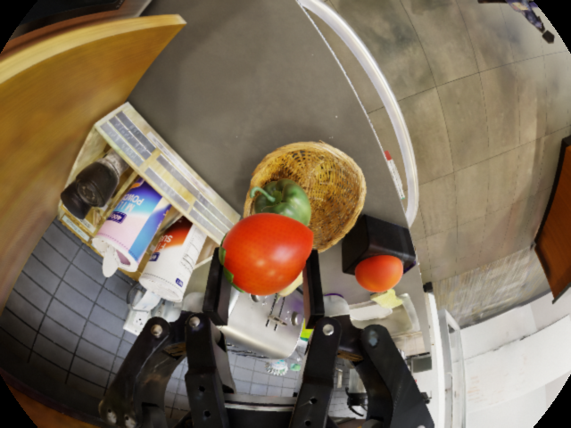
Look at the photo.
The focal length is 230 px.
(1) Depth to the brown basket at pixel 313,169, please. Report lengths in cm. Round it. Just the number.
Solution: 32
(2) Do you think the red fruit at pixel 253,254 or the spot at 315,366 is closer to the camera?
Solution: spot at 315,366
(3) depth check: the spot at 137,246 beyond the spot at 150,353?
Solution: Yes.
(4) The spot at 251,349 vs the spot at 330,367: is the first one farther from the camera?
Solution: Yes.
(5) Need the camera-distance difference: the spot at 407,72 minus the spot at 387,267. Report lengths in cm. Round it. Just the number.
Solution: 51
(6) Length of the straight line joining the red fruit at pixel 253,254 and the spot at 251,349, in cm? Round it. Just the number.
Solution: 47
